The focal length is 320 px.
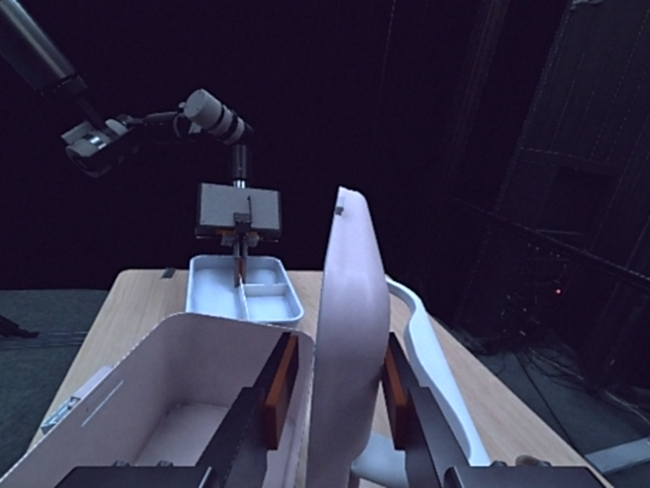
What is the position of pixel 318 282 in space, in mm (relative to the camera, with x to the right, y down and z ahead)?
(-11, 89, 751)

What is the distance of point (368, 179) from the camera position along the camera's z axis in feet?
5.916

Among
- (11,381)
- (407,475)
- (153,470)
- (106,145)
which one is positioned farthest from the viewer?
(11,381)

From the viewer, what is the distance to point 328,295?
106 mm

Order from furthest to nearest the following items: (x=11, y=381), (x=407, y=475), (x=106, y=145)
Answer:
(x=11, y=381)
(x=106, y=145)
(x=407, y=475)

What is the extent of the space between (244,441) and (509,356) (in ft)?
6.512

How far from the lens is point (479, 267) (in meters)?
1.708

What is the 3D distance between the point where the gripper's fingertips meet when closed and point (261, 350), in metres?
0.248

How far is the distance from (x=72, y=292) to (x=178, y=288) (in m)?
1.390

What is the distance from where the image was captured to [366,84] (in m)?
1.651

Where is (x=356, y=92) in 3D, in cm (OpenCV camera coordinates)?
(16.6, -76.8, 163.5)

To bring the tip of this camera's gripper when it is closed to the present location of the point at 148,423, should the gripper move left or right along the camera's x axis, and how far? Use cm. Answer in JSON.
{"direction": "left", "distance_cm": 18.1}

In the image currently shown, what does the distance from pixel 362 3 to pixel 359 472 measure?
1860 mm

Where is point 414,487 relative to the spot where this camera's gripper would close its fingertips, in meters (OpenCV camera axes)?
(0.016, 0.016, -0.058)

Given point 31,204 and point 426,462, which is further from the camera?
point 31,204

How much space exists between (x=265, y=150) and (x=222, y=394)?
146.6 cm

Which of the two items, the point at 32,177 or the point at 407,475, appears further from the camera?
the point at 32,177

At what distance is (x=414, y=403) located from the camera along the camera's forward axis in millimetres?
82

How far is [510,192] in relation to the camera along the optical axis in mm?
1549

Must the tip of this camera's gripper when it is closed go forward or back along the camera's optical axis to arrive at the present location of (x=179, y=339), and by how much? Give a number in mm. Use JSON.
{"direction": "forward", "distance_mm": 222}

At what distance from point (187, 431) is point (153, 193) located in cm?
150.1

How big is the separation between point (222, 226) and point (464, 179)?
151.6 centimetres

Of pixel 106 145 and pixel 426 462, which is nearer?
pixel 426 462

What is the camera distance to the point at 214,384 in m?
0.380

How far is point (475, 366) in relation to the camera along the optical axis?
0.541 meters

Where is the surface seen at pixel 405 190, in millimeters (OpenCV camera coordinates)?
(477, -310, 1874)

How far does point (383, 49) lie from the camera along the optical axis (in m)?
1.589
